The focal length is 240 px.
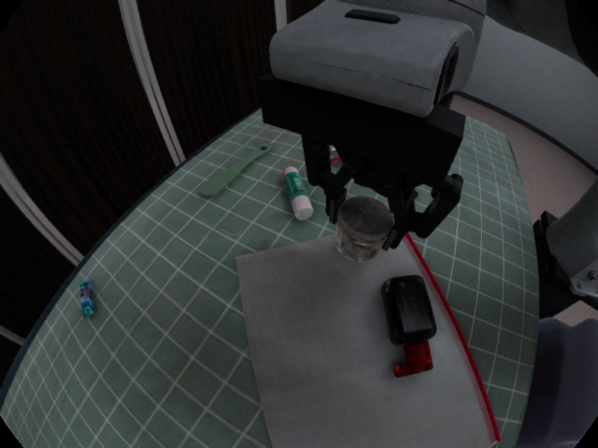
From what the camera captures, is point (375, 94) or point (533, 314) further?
point (533, 314)

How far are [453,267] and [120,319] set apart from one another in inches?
18.06

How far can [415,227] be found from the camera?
19.5 cm

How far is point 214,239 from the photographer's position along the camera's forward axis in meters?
0.33

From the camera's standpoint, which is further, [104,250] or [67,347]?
[104,250]

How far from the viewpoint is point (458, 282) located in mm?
273

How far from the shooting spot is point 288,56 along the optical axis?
0.240 ft

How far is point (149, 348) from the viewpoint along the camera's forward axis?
0.23 metres

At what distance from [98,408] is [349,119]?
392 millimetres

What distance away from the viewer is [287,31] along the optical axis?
0.236 feet

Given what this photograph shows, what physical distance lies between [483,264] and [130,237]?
55.0 centimetres

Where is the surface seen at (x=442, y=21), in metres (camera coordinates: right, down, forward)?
(0.059, -0.083, 0.063)

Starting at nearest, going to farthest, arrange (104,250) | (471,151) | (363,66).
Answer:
(363,66), (104,250), (471,151)

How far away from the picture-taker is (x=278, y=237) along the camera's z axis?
32.8 centimetres

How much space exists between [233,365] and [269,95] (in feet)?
0.82

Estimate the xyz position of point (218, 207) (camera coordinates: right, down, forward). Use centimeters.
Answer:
(-12.6, -2.5, 36.6)

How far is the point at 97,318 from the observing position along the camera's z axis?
9.65 inches
